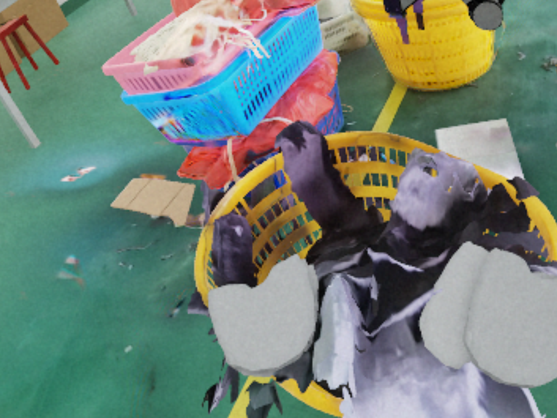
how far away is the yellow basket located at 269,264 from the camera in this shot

1016 mm

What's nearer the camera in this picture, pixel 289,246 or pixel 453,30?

pixel 289,246

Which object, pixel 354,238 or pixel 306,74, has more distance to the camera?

pixel 306,74

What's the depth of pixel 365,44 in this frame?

1858 mm

